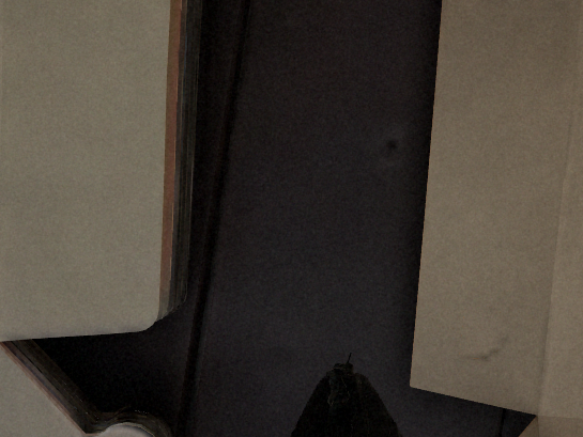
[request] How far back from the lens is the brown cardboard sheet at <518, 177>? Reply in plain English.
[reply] Measured from the camera, the brown cardboard sheet at <518, 177> is 0.163 m away.
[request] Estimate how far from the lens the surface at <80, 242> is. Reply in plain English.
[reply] Relative to the camera, the surface at <80, 242> sits at a depth of 0.154 m.
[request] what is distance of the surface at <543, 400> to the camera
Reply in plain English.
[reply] The image puts the surface at <543, 400> at a depth of 0.174 m.
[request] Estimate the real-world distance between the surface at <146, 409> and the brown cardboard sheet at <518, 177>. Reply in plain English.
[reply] Taking depth into account, the surface at <146, 409> and the brown cardboard sheet at <518, 177> are 0.114 m apart.
